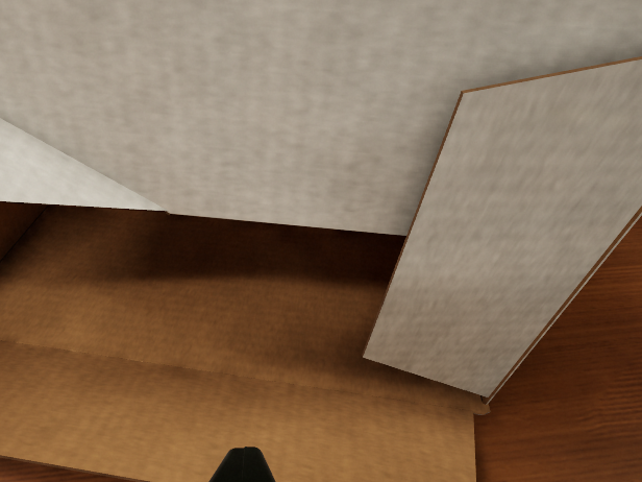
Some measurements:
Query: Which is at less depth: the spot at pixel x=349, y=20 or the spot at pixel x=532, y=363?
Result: spot at pixel x=349, y=20
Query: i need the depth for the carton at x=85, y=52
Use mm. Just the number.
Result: 112
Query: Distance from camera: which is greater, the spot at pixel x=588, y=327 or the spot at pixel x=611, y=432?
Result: spot at pixel x=588, y=327
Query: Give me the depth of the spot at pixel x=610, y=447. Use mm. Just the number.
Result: 187
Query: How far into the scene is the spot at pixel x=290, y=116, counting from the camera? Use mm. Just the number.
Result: 121
